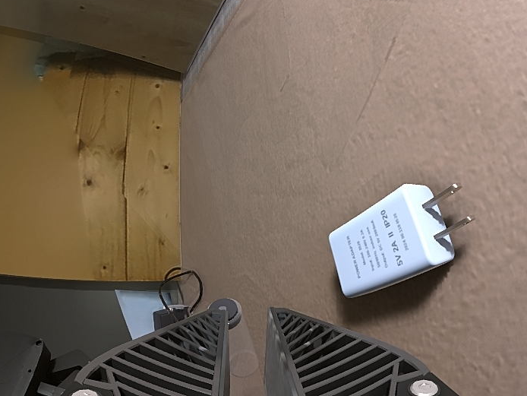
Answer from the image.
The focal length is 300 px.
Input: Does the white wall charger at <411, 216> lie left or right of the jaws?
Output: right
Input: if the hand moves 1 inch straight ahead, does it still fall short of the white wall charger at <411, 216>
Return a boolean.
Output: false
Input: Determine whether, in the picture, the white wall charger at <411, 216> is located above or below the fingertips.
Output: above
